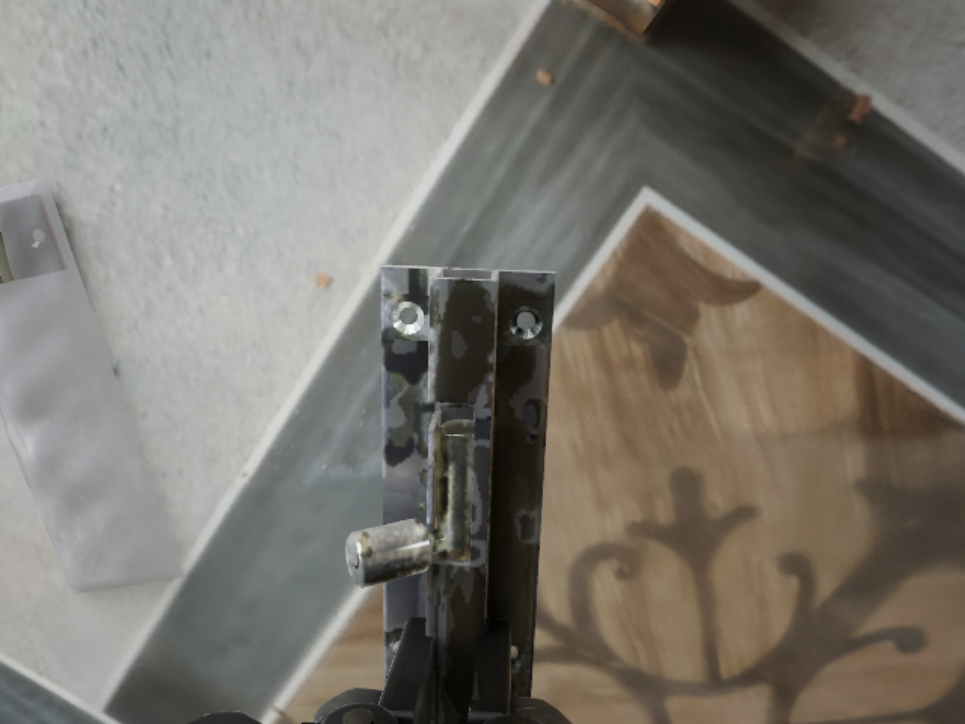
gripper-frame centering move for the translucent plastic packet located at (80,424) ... left by 12cm / up by 4cm
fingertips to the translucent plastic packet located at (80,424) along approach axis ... 5cm
